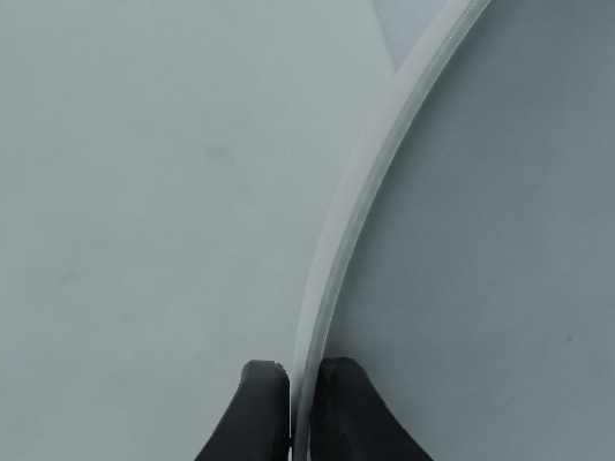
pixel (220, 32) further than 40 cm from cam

no

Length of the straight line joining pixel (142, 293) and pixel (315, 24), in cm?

Approximately 16.8 cm.

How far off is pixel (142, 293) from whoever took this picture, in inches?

Approximately 9.0 in.

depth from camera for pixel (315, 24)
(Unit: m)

About 0.350 m from the camera.

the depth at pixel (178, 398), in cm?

Roughly 22.7 cm from the viewpoint.

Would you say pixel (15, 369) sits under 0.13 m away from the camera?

no

